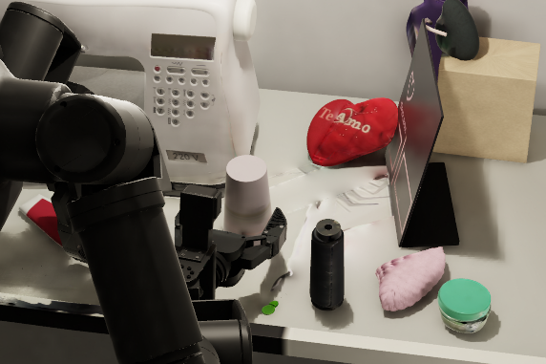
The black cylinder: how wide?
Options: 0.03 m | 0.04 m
0.04 m
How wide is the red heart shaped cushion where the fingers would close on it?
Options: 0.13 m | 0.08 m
0.08 m
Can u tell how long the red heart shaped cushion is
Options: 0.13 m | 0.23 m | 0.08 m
0.13 m
